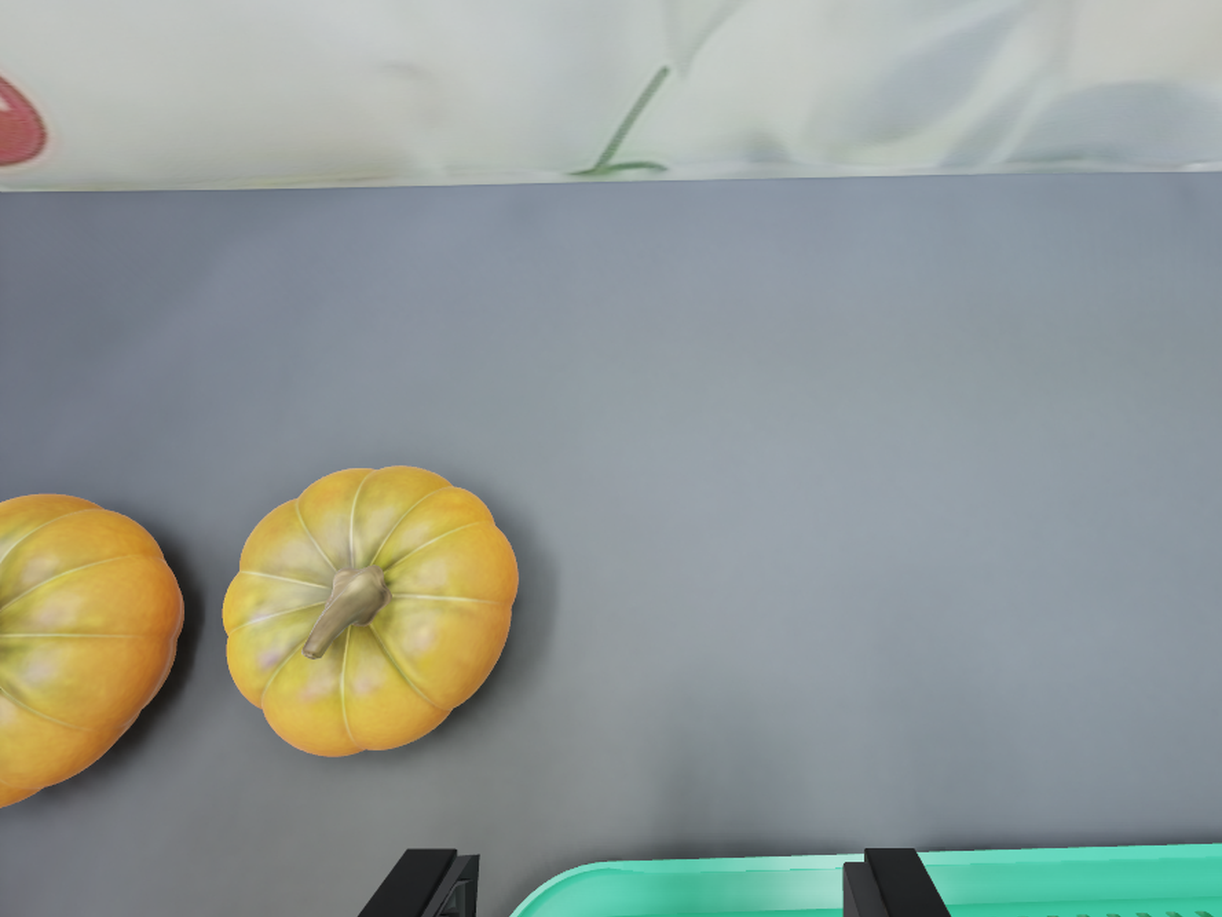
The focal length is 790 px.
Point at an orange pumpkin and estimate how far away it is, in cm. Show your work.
Pixel: (340, 650)
Endpoints: (281, 505), (457, 706)
Apparent size = √((457 - 281)² + (706 - 505)²) = 267 px
Physical size ≈ 7.3 cm
Depth = focal length × physical size / apparent size = 790 × 7.3 / 267 = 21.6 cm
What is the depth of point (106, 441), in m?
0.27
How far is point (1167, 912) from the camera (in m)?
0.21
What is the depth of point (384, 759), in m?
0.24
